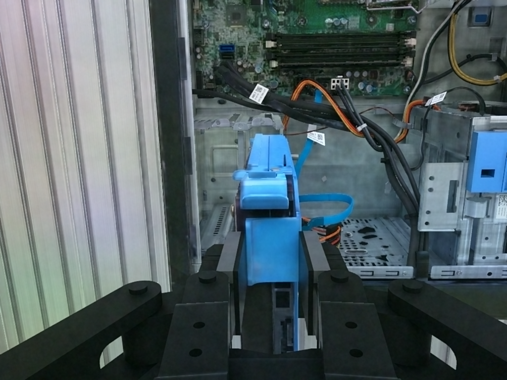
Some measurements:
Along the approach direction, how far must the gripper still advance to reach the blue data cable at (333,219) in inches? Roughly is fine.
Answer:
7
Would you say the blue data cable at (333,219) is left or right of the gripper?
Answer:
right
